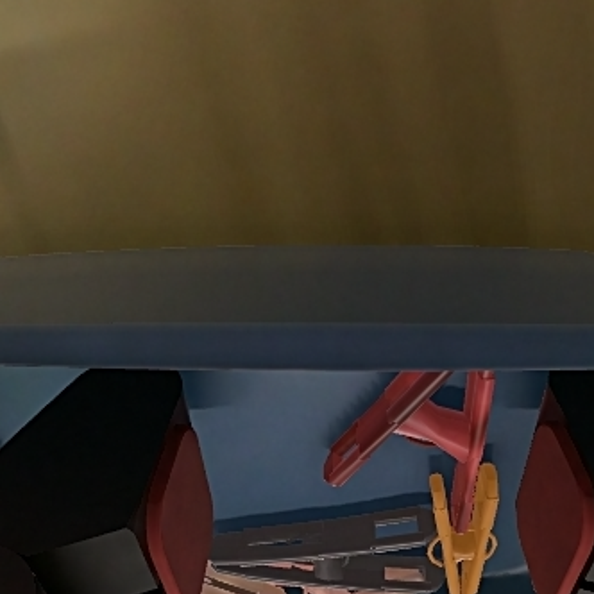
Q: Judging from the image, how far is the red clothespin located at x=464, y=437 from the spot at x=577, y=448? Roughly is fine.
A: Close to 4cm.
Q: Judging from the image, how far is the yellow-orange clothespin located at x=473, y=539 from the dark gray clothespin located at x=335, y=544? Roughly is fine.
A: Close to 4cm.
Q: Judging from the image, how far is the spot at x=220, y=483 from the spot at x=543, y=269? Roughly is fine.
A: Close to 11cm.
